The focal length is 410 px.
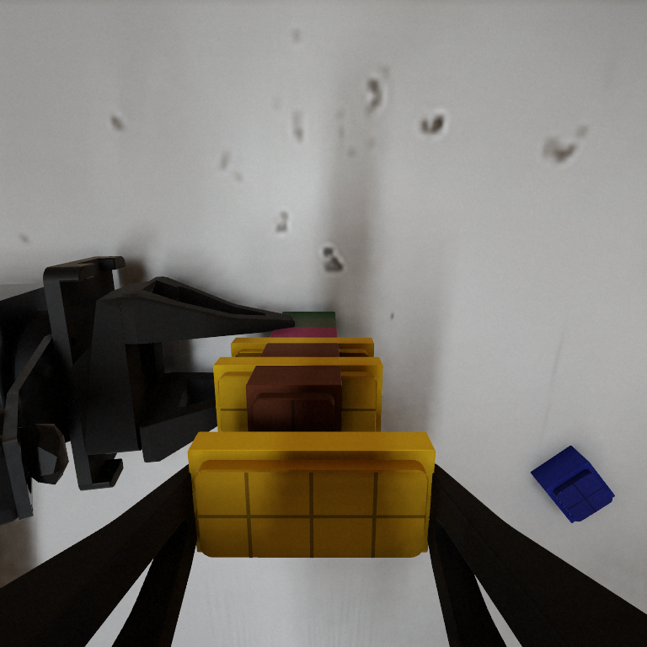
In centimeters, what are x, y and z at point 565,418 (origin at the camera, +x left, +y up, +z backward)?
(-15.6, -6.1, -26.2)

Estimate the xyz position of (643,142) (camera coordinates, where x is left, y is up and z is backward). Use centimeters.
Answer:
(-17.4, 9.8, -22.1)

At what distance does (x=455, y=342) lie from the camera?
0.249 metres

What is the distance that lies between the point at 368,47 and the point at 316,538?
0.226 meters

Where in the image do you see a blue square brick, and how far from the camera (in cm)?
[569,478], 25.1 cm

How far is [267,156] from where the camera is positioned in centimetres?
22.4

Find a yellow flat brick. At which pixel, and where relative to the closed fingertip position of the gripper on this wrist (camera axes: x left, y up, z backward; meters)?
(253, 486), offset (0.014, 0.004, 0.015)

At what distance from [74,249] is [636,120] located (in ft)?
1.053

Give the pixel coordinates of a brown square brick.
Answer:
(273,348)

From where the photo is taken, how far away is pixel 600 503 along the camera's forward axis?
0.819 feet

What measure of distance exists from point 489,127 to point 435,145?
3.0 centimetres

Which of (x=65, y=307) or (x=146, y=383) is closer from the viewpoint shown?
(x=65, y=307)

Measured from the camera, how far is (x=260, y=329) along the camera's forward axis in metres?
0.198

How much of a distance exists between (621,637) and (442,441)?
22.1cm

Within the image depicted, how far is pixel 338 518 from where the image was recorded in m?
0.103

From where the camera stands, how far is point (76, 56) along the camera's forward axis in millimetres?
212

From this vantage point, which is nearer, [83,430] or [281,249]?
[83,430]

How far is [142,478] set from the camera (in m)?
0.274

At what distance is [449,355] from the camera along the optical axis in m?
0.252

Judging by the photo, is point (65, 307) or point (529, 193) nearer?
point (65, 307)
